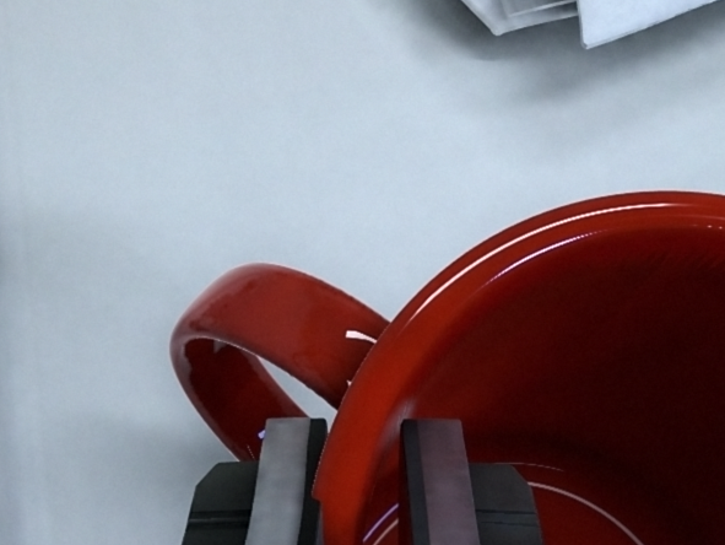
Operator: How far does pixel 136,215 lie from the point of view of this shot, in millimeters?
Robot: around 251 mm
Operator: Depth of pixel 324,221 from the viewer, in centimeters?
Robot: around 25.0 cm
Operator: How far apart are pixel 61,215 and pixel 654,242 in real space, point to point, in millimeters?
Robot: around 137 mm
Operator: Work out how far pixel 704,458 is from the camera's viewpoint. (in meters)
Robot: around 0.196 m
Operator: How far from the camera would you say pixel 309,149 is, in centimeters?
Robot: around 25.7 cm
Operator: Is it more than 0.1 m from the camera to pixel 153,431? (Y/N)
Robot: Y
